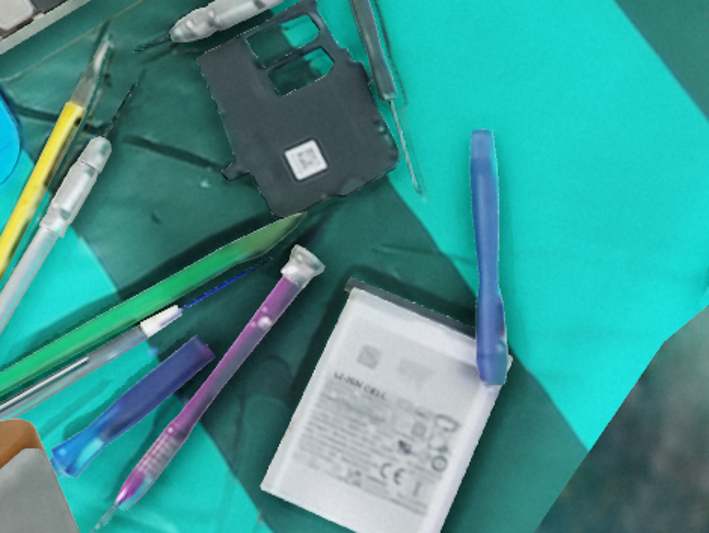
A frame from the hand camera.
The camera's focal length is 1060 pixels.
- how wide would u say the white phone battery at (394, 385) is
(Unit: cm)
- Approximately 5.2cm
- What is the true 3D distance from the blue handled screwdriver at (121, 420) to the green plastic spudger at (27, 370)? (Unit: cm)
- Approximately 3.4cm
